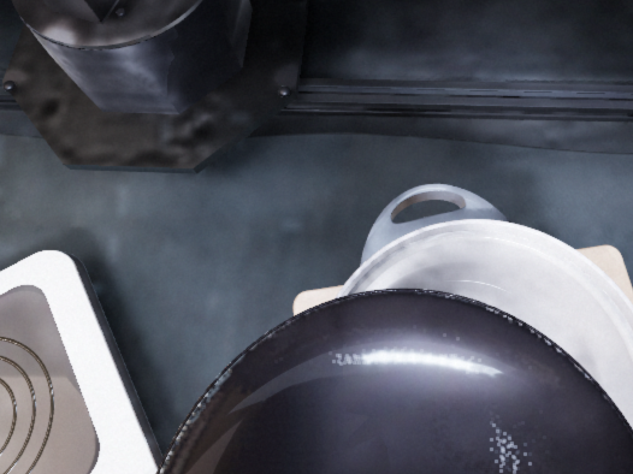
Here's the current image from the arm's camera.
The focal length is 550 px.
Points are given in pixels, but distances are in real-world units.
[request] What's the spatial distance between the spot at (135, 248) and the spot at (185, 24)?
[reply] 150 millimeters
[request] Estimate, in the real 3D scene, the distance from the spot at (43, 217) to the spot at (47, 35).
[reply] 131 millimeters
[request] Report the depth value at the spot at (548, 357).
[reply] 125 millimeters
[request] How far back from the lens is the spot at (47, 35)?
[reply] 316 millimeters
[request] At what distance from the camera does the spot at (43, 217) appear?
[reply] 398 millimeters
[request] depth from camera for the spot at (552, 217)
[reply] 354 millimeters
